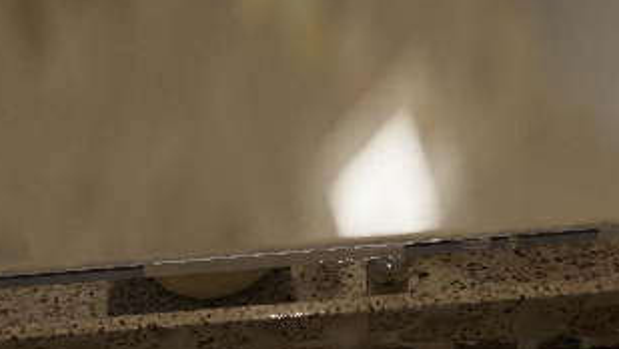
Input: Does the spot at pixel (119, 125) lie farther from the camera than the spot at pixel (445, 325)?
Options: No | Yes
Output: No
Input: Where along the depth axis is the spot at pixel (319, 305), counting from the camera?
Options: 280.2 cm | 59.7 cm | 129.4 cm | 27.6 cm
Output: 129.4 cm
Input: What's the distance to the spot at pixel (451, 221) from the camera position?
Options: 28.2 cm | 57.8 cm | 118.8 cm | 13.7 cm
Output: 118.8 cm
